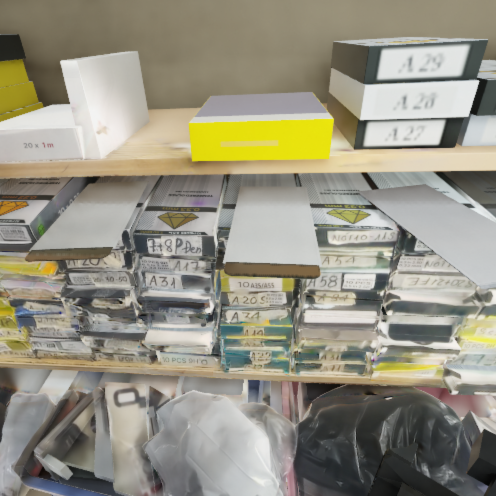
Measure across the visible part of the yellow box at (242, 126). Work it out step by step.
Physical size ≈ 13.3 cm
Opposite edges: (189, 127), (332, 125)
Size in pixels = √((332 − 189)² + (127 − 125)²) = 143 px
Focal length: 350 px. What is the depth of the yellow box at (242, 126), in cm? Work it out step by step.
Depth = focal length × physical size ÷ size in pixels = 350 × 13.3 ÷ 143 = 32.6 cm
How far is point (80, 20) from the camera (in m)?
0.564
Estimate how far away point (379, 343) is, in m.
0.447
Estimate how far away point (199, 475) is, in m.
0.532
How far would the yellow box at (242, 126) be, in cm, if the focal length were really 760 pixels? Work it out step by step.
Depth = focal length × physical size ÷ size in pixels = 760 × 13.3 ÷ 143 = 70.7 cm
